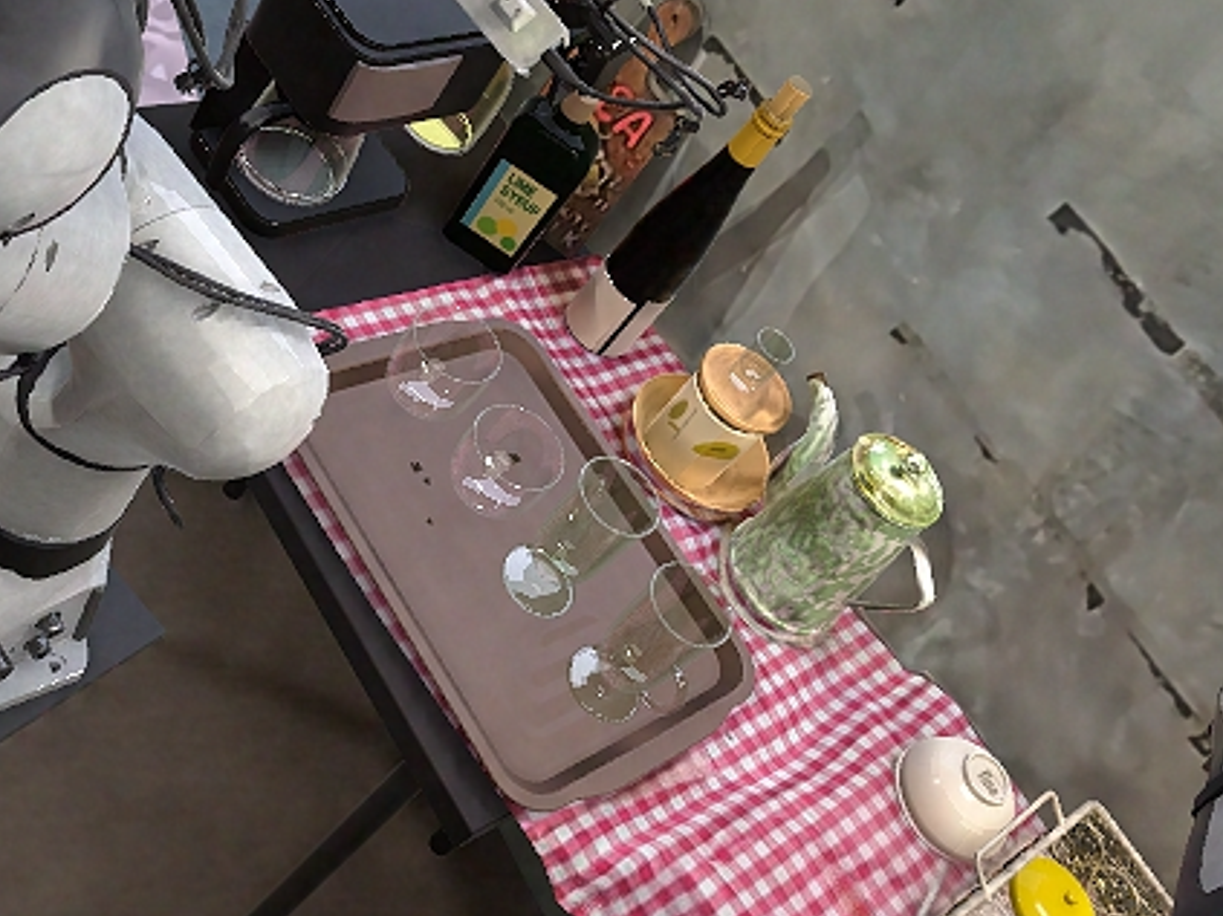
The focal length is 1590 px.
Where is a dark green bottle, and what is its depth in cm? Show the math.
Position in the image: (492, 223)
Opposite edges: (486, 159), (560, 208)
Size in pixels = sqrt((560 - 486)^2 + (208 - 159)^2) = 89 px
Physical size ≈ 8.3 cm
Distance = focal length * physical size / size in pixels = 1590 * 8.3 / 89 = 148.3 cm
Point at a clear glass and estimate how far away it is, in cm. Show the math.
Position in the image: (513, 452)
Opposite edges: (465, 502), (546, 422)
Size in pixels = sqrt((546 - 465)^2 + (502 - 422)^2) = 114 px
Physical size ≈ 10.1 cm
Distance = focal length * physical size / size in pixels = 1590 * 10.1 / 114 = 140.9 cm
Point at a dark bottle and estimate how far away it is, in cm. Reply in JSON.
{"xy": [643, 287], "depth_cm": 149.1}
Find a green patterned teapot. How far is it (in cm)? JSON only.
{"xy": [813, 570], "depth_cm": 140.1}
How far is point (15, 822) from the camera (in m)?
1.74
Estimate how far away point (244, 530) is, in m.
2.11
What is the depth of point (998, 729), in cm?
145.0
